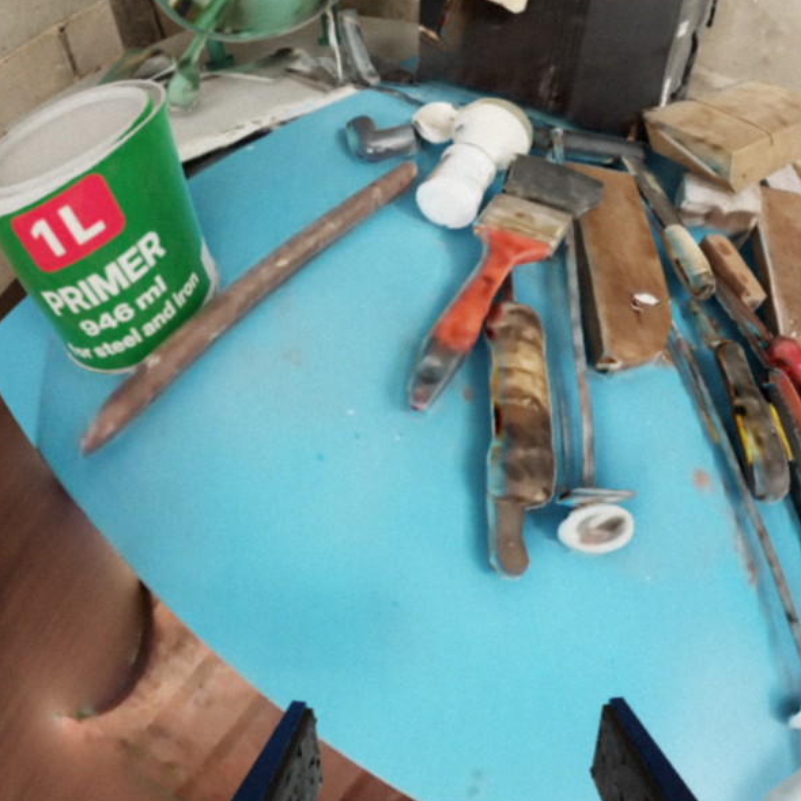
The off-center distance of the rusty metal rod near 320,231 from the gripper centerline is 0.077 metres to the left.
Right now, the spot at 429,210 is 0.288 metres from the gripper tips.
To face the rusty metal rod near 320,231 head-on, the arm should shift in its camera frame up.
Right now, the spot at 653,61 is 0.449 metres from the gripper tips.
